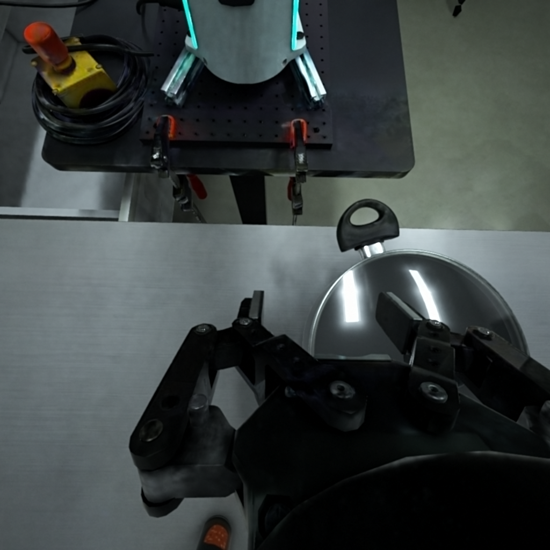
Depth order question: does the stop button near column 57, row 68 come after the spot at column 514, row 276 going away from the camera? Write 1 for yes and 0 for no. 0
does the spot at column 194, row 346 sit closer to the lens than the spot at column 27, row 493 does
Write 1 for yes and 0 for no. 1
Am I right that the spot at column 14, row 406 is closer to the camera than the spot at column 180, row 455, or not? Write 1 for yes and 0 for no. 0
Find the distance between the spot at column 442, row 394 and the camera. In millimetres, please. 65mm
